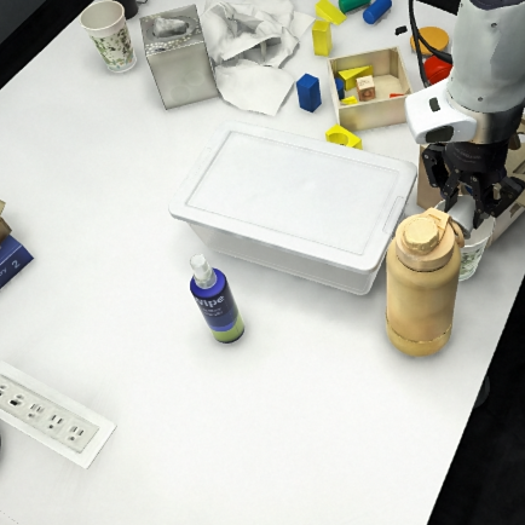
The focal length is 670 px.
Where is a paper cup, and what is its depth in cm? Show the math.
Position in the image: (99, 22)
Edges: (95, 46), (126, 26)
Size in pixels = sqrt((126 - 95)**2 + (46 - 26)**2) = 37 px
Actual size ~ 7.2 cm
Depth = focal length * actual size / size in pixels = 670 * 7.2 / 37 = 130.4 cm
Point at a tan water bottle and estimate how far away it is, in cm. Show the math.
Position in the image: (415, 324)
Edges: (387, 295), (455, 299)
Size in pixels = sqrt((455 - 387)**2 + (299 - 295)**2) = 68 px
Actual size ~ 8.7 cm
Depth = focal length * actual size / size in pixels = 670 * 8.7 / 68 = 85.7 cm
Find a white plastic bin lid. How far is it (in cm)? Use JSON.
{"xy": [327, 185], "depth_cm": 99.5}
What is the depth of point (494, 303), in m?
0.992
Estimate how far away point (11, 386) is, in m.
1.018
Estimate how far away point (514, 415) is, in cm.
160.7
